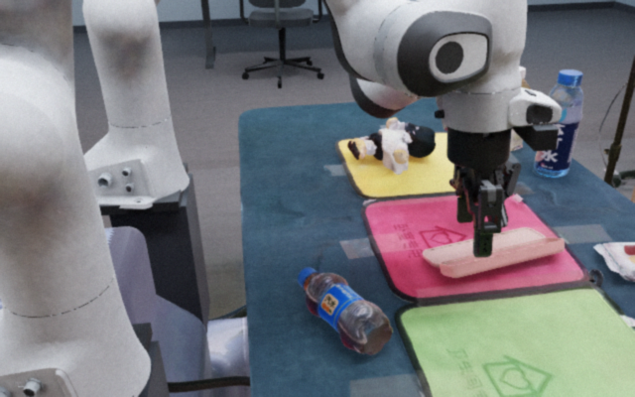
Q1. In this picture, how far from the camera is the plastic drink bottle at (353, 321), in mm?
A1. around 674 millimeters

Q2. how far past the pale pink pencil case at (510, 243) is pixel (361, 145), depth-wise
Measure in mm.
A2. around 268 millimeters

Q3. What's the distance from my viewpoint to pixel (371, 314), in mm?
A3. around 678 millimeters

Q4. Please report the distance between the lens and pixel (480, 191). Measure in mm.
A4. around 651 millimeters

